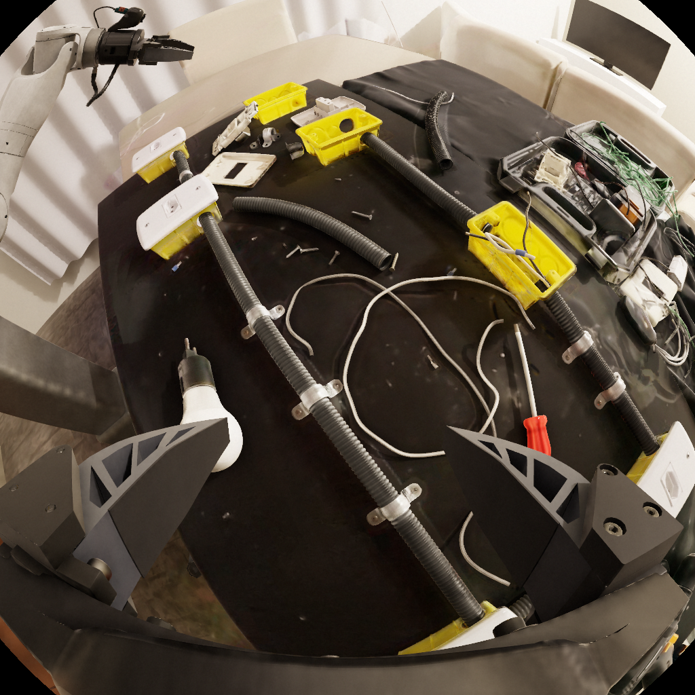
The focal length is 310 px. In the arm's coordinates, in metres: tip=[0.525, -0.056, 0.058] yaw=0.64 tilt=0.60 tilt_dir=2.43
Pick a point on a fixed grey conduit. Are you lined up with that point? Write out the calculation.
Fixed grey conduit: pixel (309, 398)
Going straight down, the gripper lands at: (357, 453)
Offset right in the image ≈ -0.042 m
Offset up in the image ≈ 0.045 m
Image right, in the arm's axes = (cos(yaw), sin(yaw)) = (cos(0.64), sin(0.64)) = (0.802, 0.597)
Image up, in the arm's axes = (-sin(yaw), cos(yaw)) = (-0.597, 0.802)
Move = offset right × image right + offset up × image up = -0.042 × (0.802, 0.597) + 0.045 × (-0.597, 0.802) = (-0.061, 0.011) m
Goal = tip + move = (0.525, -0.056) + (-0.061, 0.011) = (0.464, -0.045) m
Length of the move = √((-0.061)² + 0.011²) = 0.062 m
Lined up (within 0.02 m)? 0.062 ≥ 0.02, so no
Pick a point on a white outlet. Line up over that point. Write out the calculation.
White outlet: pixel (160, 232)
Going straight down, the gripper lands at: (357, 453)
Offset right in the image ≈ -0.241 m
Offset up in the image ≈ 0.231 m
Image right, in the arm's axes = (cos(yaw), sin(yaw)) = (cos(0.64), sin(0.64)) = (0.802, 0.597)
Image up, in the arm's axes = (-sin(yaw), cos(yaw)) = (-0.597, 0.802)
Move = offset right × image right + offset up × image up = -0.241 × (0.802, 0.597) + 0.231 × (-0.597, 0.802) = (-0.331, 0.041) m
Goal = tip + move = (0.525, -0.056) + (-0.331, 0.041) = (0.194, -0.015) m
Length of the move = √((-0.331)² + 0.041²) = 0.334 m
Lined up before moving (within 0.02 m)? 0.334 ≥ 0.02, so no
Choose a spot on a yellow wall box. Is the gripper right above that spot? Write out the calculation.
Yellow wall box: pixel (522, 265)
Going straight down, the gripper lands at: (357, 453)
Offset right in the image ≈ 0.183 m
Offset up in the image ≈ 0.193 m
Image right, in the arm's axes = (cos(yaw), sin(yaw)) = (cos(0.64), sin(0.64)) = (0.802, 0.597)
Image up, in the arm's axes = (-sin(yaw), cos(yaw)) = (-0.597, 0.802)
Move = offset right × image right + offset up × image up = 0.183 × (0.802, 0.597) + 0.193 × (-0.597, 0.802) = (0.032, 0.264) m
Goal = tip + move = (0.525, -0.056) + (0.032, 0.264) = (0.557, 0.208) m
Length of the move = √(0.032² + 0.264²) = 0.266 m
Lined up (within 0.02 m)? 0.266 ≥ 0.02, so no
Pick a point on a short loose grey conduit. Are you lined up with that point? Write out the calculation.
Short loose grey conduit: pixel (353, 243)
Going straight down, the gripper lands at: (357, 453)
Offset right in the image ≈ -0.007 m
Offset up in the image ≈ 0.208 m
Image right, in the arm's axes = (cos(yaw), sin(yaw)) = (cos(0.64), sin(0.64)) = (0.802, 0.597)
Image up, in the arm's axes = (-sin(yaw), cos(yaw)) = (-0.597, 0.802)
Move = offset right × image right + offset up × image up = -0.007 × (0.802, 0.597) + 0.208 × (-0.597, 0.802) = (-0.130, 0.163) m
Goal = tip + move = (0.525, -0.056) + (-0.130, 0.163) = (0.395, 0.107) m
Length of the move = √((-0.130)² + 0.163²) = 0.208 m
Lined up (within 0.02 m)? 0.208 ≥ 0.02, so no
